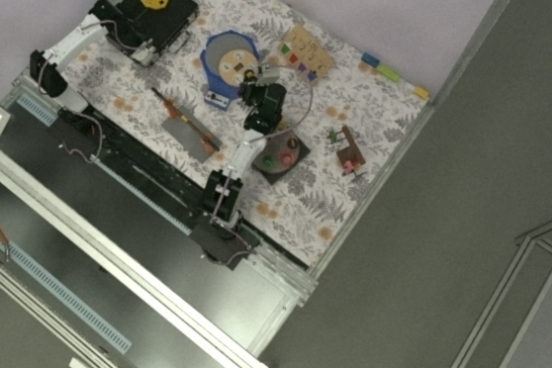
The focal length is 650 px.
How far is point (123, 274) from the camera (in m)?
1.07
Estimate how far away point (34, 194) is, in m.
1.13
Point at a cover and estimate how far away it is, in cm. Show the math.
Position in the image: (213, 64)
Endpoints: (206, 66), (245, 39)
Apparent span = √((245 - 206)² + (66 - 39)²) = 47 px
Physical span ≈ 15.8 cm
Depth = focal length × physical span / apparent span = 650 × 15.8 / 47 = 218.5 cm
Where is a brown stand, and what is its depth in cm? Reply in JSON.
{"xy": [351, 152], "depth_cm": 208.6}
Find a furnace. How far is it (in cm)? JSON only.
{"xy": [218, 88], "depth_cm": 219.0}
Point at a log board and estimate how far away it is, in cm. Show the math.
Position in the image: (304, 43)
Endpoints: (286, 35), (324, 74)
Apparent span = √((324 - 286)² + (74 - 35)²) = 54 px
Physical span ≈ 19.6 cm
Depth = focal length × physical span / apparent span = 650 × 19.6 / 54 = 235.9 cm
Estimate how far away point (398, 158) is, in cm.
220.2
